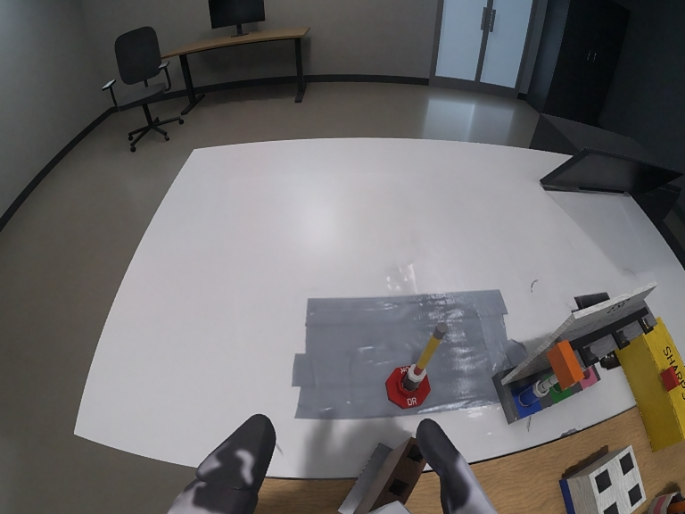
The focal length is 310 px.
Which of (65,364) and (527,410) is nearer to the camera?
(527,410)

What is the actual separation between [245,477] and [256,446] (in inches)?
0.49

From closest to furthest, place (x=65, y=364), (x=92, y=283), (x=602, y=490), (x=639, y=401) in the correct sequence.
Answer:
(x=602, y=490), (x=639, y=401), (x=65, y=364), (x=92, y=283)

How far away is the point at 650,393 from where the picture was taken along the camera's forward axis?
0.293 metres

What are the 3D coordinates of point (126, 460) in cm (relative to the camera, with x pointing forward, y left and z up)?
(83.1, 84.3, -79.5)

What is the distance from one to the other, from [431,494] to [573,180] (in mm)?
797

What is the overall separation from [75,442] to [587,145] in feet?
8.683

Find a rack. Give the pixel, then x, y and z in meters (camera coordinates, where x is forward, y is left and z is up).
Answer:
[610,319], at (0.257, -0.301, -0.071)

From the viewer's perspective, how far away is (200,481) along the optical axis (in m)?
0.074

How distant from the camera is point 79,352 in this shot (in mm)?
1118

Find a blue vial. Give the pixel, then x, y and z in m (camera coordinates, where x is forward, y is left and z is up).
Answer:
[532, 396], at (0.315, -0.239, -0.175)

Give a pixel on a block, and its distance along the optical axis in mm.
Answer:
(587, 490), 217 mm

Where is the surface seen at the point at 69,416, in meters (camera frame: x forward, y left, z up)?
(0.899, 1.235, -0.720)

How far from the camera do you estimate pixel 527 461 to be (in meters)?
0.301

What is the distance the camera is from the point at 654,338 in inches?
12.55

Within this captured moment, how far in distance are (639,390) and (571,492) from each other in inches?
8.98

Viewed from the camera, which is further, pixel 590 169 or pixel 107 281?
pixel 107 281

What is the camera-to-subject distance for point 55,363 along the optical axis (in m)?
1.055

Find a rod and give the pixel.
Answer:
[413, 380]

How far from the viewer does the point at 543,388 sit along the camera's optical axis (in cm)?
30.0

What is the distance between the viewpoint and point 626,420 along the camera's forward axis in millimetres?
306
